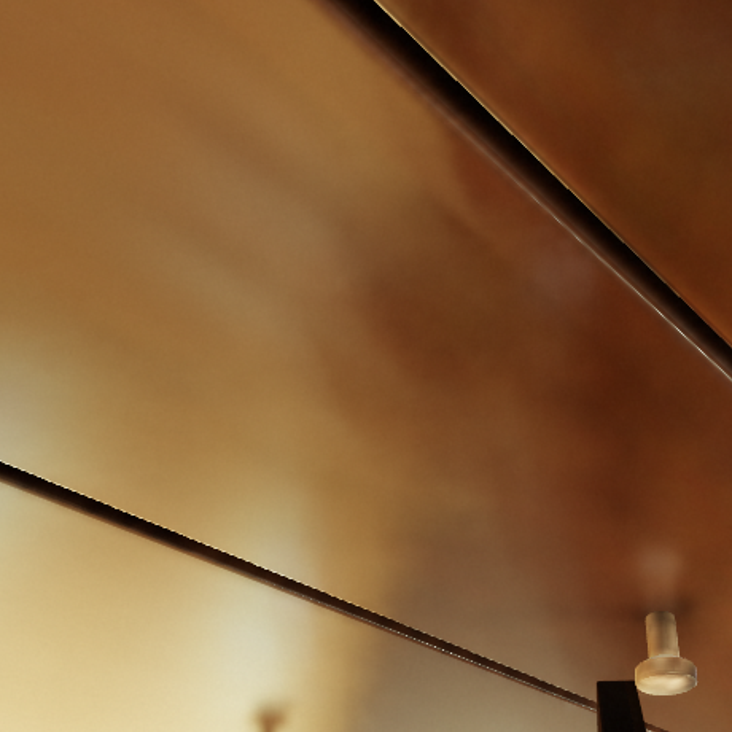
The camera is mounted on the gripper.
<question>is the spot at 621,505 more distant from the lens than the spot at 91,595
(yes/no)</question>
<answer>No.</answer>
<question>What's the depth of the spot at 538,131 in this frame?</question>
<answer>0.099 m.</answer>
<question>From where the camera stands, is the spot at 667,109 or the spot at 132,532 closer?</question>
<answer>The spot at 667,109.</answer>
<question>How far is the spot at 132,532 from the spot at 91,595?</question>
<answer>0.034 m.</answer>
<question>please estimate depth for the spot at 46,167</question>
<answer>0.113 m.</answer>
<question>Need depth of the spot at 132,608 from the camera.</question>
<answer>0.208 m.</answer>
